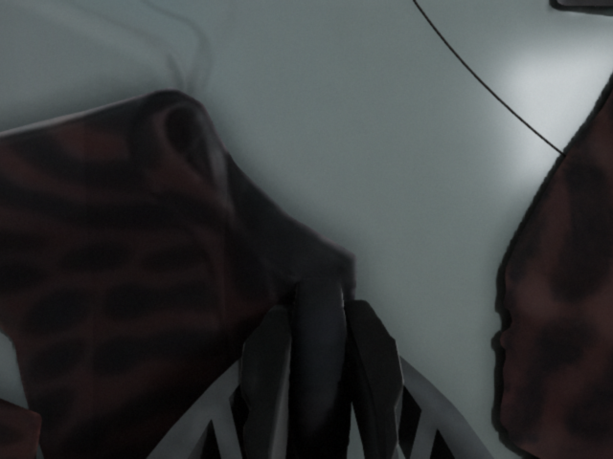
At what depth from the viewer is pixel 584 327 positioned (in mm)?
118

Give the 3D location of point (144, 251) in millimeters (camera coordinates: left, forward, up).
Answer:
(33, 121, -5)

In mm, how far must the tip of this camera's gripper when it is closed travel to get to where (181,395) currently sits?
34

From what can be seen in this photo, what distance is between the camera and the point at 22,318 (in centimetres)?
12.6

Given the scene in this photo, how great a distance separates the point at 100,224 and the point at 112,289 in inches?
0.55

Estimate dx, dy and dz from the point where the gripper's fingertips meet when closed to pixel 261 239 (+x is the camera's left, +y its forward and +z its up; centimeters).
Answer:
(1.1, 0.4, 1.8)

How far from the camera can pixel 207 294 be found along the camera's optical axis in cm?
11.5

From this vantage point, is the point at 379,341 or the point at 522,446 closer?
the point at 379,341

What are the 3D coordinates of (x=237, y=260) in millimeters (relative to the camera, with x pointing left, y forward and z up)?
(13, 111, -6)

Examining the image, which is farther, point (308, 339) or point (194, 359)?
point (194, 359)

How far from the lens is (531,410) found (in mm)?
122

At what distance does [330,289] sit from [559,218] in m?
0.056

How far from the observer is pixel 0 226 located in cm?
12.3

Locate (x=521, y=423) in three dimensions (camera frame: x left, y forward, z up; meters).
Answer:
(-0.046, 0.122, -0.041)

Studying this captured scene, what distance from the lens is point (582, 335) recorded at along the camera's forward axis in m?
0.118

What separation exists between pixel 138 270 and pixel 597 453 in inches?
3.99

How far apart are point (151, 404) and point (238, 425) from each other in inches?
1.52

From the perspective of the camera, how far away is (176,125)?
0.119m

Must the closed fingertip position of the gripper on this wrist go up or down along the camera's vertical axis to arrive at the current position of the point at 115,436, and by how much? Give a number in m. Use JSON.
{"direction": "down", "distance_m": 0.024}

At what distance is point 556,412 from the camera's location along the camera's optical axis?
12.0 centimetres

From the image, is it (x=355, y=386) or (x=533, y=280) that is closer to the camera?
(x=355, y=386)

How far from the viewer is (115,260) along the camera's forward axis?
123mm

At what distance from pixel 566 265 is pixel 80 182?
103 mm

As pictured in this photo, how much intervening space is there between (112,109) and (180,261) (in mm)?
34

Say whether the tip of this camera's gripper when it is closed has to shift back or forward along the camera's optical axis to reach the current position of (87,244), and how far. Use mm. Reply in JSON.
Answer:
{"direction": "forward", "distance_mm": 19}
